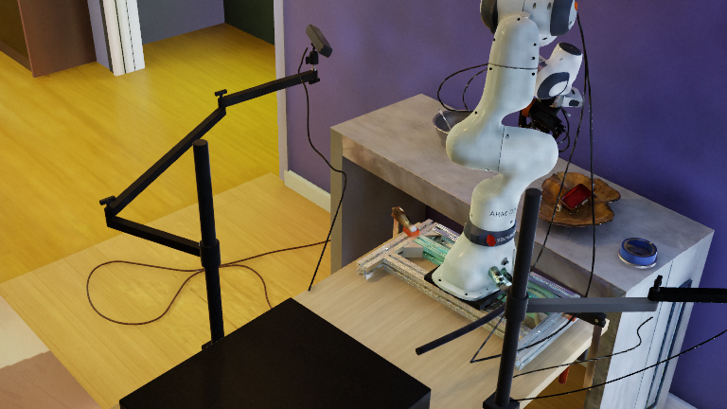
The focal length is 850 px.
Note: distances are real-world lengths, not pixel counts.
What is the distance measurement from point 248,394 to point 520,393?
58.9 cm

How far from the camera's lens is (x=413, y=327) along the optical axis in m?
2.009

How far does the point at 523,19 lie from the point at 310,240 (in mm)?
2011

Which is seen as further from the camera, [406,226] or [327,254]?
[327,254]

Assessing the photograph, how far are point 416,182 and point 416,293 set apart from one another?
63.5 centimetres

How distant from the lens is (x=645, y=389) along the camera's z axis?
2606 mm

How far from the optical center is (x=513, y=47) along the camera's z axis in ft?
6.077

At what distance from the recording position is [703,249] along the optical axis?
244.4 centimetres

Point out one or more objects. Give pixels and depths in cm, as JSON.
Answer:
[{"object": "blue masking tape", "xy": [643, 244], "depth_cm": 233.0}, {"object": "red toy wagon", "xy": [573, 198], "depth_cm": 248.6}]

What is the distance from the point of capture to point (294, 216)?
3.865m

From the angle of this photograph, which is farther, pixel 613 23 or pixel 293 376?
pixel 613 23

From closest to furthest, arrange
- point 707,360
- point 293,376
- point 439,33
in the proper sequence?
point 293,376 < point 707,360 < point 439,33

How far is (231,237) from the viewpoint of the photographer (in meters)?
3.712

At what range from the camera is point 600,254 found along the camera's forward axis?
7.621 ft

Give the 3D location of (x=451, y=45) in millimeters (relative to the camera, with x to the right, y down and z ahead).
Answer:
(309, -560, 2989)

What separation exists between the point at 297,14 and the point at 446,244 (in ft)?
5.441

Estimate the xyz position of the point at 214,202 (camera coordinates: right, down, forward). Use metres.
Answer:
(-0.696, -0.011, 3.952)

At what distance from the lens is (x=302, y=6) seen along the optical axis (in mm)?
3527
